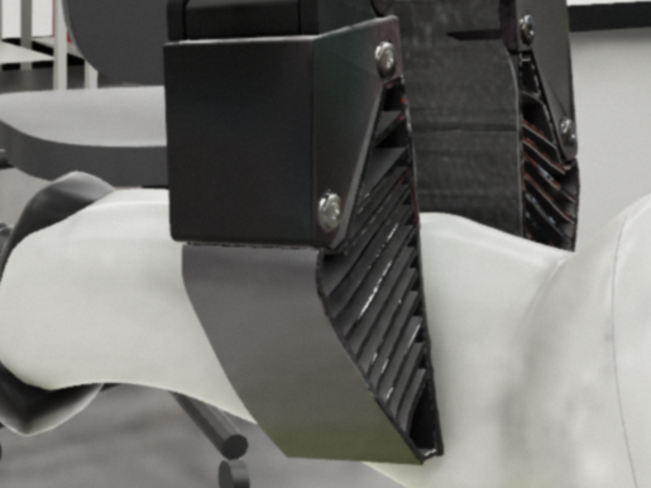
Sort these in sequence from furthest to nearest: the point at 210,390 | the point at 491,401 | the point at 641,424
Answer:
the point at 210,390
the point at 491,401
the point at 641,424

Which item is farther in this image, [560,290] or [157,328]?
[157,328]

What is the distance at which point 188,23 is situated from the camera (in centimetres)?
31.7

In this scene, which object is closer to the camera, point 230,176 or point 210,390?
point 230,176

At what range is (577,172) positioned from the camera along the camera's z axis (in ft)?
1.27

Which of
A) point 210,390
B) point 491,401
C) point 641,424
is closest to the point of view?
point 641,424

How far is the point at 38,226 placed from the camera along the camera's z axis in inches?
14.90

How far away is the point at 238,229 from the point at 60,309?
7.0 cm

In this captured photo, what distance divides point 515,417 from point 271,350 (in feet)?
0.13

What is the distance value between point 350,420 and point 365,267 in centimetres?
2.5

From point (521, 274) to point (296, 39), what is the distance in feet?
0.19

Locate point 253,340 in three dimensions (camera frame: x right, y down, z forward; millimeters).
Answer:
(-11, 15, 324)

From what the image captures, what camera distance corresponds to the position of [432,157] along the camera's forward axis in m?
0.37

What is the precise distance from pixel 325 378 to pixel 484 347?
29 millimetres

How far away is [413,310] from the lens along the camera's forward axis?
33.1cm

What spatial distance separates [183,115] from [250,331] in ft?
0.11

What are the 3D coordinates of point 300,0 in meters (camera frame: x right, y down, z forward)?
(-0.004, -0.035, 0.307)

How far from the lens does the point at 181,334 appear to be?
14.32 inches

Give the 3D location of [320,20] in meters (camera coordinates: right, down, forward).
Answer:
(-0.001, -0.032, 0.307)

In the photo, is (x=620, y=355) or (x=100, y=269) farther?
(x=100, y=269)

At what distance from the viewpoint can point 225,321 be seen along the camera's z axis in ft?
1.06

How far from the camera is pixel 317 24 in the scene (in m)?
0.31

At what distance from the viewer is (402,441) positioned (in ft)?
1.08
